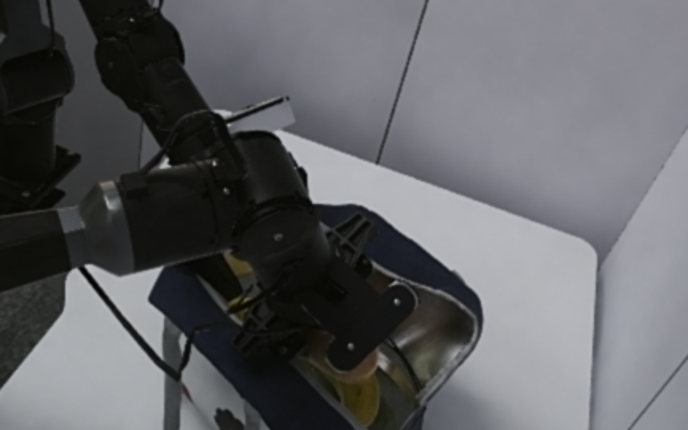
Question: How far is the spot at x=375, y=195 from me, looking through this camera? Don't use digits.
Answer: forty-five inches

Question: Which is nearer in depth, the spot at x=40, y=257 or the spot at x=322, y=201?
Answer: the spot at x=40, y=257

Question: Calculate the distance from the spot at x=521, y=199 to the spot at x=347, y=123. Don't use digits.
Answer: eleven inches

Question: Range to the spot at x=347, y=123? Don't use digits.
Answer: forty-nine inches

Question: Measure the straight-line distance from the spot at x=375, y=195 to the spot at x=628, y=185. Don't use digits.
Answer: fourteen inches

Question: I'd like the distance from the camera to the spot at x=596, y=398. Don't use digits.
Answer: thirty-seven inches

